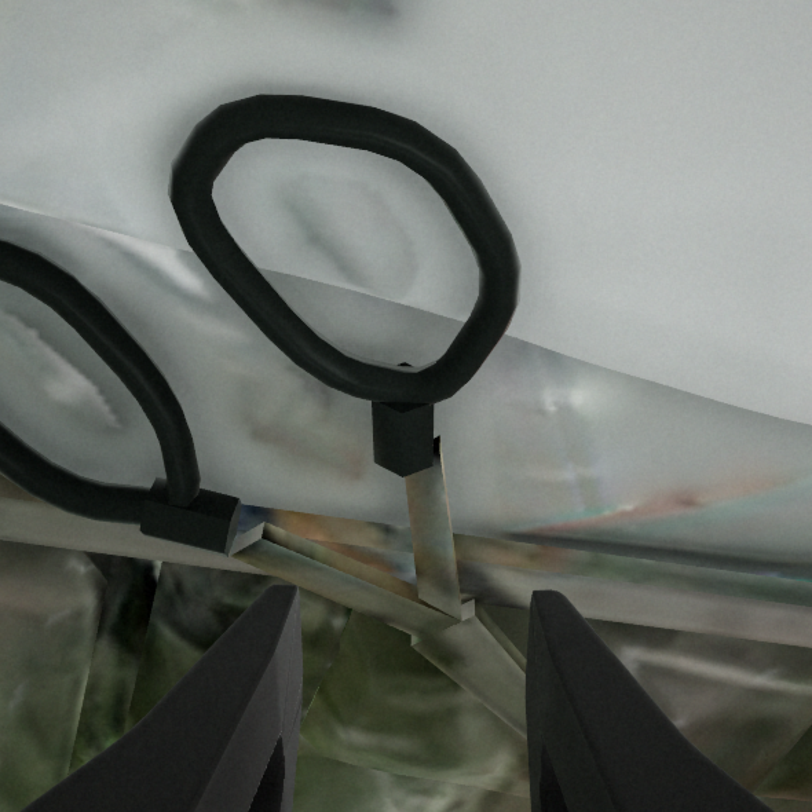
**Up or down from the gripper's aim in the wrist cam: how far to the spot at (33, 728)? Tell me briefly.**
6.7cm down in the tool frame.

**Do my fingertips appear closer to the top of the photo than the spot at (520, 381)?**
No.

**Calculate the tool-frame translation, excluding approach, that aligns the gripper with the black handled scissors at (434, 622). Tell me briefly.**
The gripper should go 0.2cm to the right and 3.1cm down.

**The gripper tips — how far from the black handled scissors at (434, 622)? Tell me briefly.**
The black handled scissors are 4.8cm away.

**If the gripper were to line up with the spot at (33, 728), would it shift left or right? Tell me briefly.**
My answer: left.

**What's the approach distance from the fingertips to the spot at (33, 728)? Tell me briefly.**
Around 4.9cm to go.

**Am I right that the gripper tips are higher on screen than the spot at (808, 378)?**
No.

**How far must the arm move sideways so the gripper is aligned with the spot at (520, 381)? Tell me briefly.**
About 1.4cm to the right, I think.

